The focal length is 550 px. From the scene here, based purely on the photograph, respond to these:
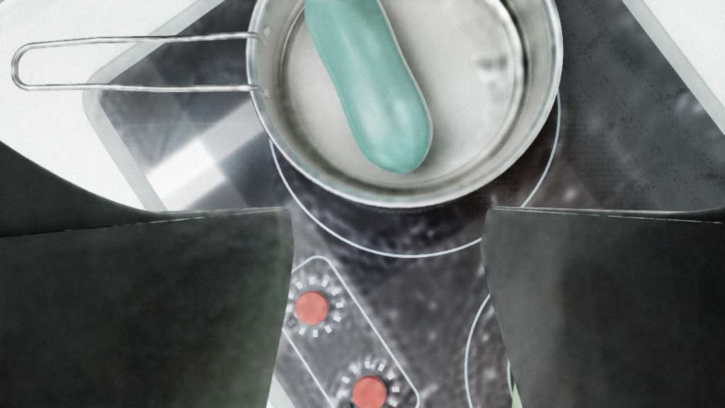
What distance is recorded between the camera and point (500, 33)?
19.9cm

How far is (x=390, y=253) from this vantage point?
7.84 inches

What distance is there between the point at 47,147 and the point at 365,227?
13.0 centimetres

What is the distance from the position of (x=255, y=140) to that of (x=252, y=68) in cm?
3.3

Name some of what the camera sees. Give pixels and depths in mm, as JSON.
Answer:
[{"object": "green toy vegetable", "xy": [403, 127], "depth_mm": 172}]

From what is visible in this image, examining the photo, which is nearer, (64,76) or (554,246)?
(554,246)

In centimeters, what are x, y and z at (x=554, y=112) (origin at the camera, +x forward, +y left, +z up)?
(19.7, -6.9, 3.3)

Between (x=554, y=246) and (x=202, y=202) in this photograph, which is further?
(x=202, y=202)

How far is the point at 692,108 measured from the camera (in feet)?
0.64

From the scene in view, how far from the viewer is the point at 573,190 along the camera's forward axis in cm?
19.6

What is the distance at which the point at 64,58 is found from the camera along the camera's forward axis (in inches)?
8.51

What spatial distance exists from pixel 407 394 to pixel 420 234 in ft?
0.19

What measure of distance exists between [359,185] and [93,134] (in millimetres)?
108

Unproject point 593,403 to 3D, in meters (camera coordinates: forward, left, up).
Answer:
(0.065, -0.028, -0.024)

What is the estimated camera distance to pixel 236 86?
0.582 ft

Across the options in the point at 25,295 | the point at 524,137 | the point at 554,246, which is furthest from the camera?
the point at 524,137

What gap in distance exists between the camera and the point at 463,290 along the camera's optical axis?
19.7cm

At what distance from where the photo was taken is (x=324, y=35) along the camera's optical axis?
179 millimetres
